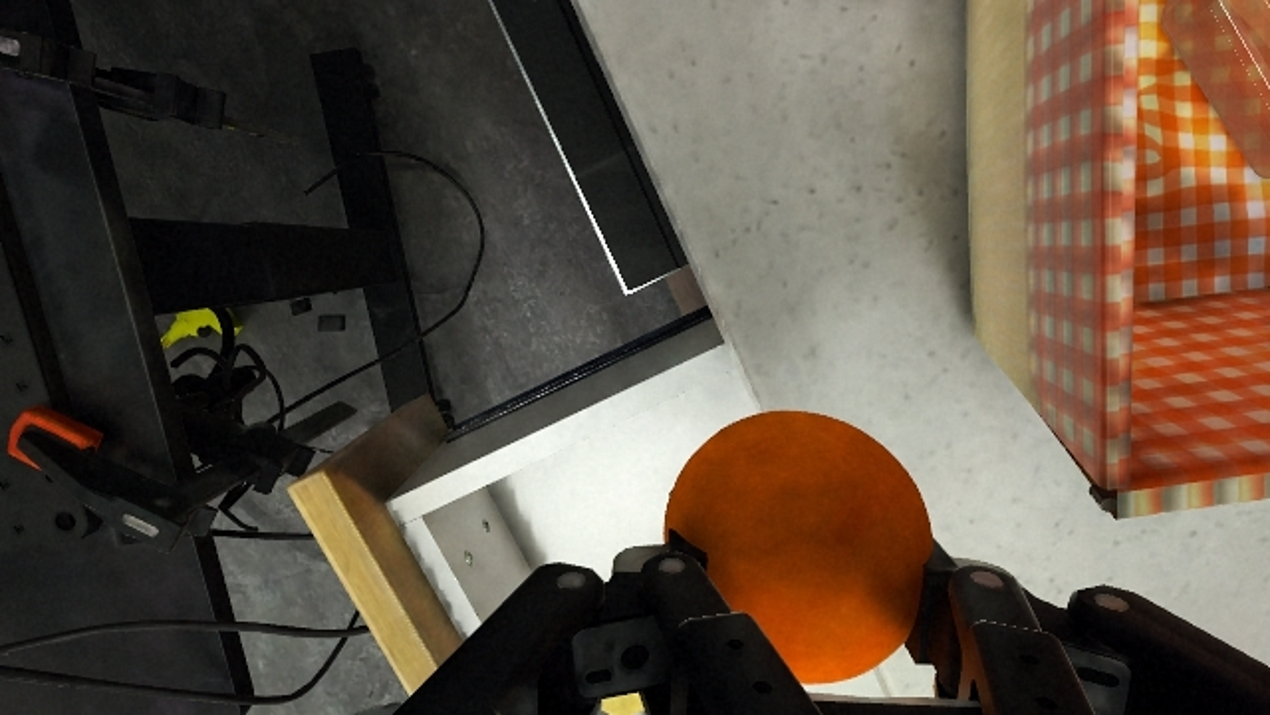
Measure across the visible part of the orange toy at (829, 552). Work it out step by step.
Actual size ≈ 5.5 cm
Endpoints: (714, 433), (908, 633)
Size in the image = √((908 - 714)² + (633 - 433)²) = 279 px
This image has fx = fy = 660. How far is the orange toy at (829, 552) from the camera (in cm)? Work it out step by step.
Distance from the camera = focal length × actual size / size in the image = 660 × 5.5 / 279 = 13.0 cm
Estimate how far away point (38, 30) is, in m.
0.33
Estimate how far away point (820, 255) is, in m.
0.23
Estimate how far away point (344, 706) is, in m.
1.22
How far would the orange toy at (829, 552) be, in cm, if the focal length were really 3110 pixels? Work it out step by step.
Distance from the camera = focal length × actual size / size in the image = 3110 × 5.5 / 279 = 61.3 cm
